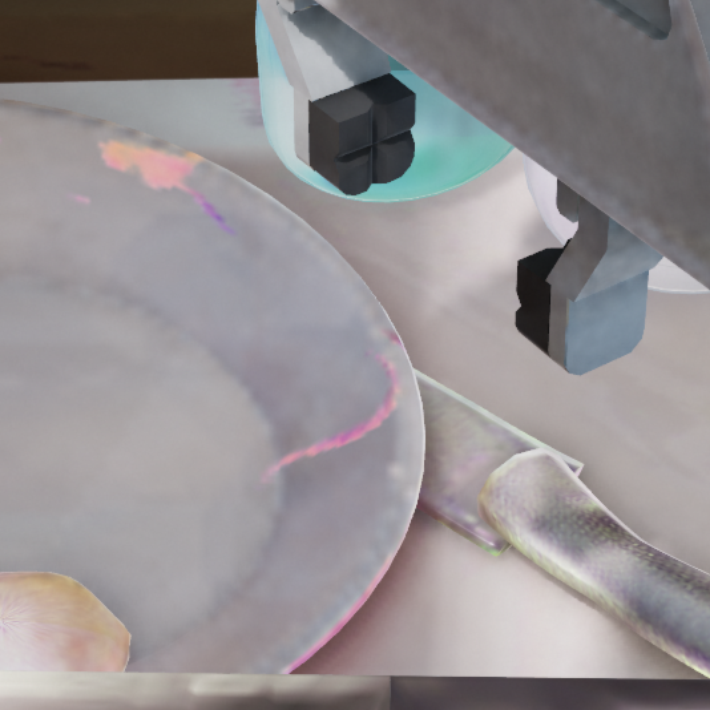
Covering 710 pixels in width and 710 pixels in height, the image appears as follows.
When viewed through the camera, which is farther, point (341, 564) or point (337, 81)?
point (341, 564)

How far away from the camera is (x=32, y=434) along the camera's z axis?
805mm

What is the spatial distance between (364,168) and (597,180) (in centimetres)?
10.0

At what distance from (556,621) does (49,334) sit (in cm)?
15.5

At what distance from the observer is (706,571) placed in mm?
774

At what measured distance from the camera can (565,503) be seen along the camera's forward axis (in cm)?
77.5

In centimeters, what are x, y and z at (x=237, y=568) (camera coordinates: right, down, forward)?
(-2.8, 5.0, 77.3)

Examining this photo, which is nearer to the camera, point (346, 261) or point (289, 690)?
point (289, 690)

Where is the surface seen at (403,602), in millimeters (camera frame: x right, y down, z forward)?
(11, 58, 769)

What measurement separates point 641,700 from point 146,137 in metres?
0.48

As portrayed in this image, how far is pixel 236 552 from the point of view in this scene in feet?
2.55

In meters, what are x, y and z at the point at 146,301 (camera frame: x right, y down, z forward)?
(-0.053, -0.014, 0.835)

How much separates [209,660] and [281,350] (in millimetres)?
103

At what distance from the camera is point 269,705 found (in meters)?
0.39

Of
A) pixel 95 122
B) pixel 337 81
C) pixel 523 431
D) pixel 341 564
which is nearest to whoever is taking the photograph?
pixel 337 81

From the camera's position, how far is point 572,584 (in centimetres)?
76.2

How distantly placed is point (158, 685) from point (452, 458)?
1.336ft

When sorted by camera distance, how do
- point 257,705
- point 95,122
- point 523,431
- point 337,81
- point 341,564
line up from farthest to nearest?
point 95,122
point 523,431
point 341,564
point 337,81
point 257,705

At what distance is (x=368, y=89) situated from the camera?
0.61 metres

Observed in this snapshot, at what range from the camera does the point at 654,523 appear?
0.79m

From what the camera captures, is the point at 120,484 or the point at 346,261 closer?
the point at 120,484

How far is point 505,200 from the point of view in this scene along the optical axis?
0.87 metres

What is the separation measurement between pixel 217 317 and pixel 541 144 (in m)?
0.30
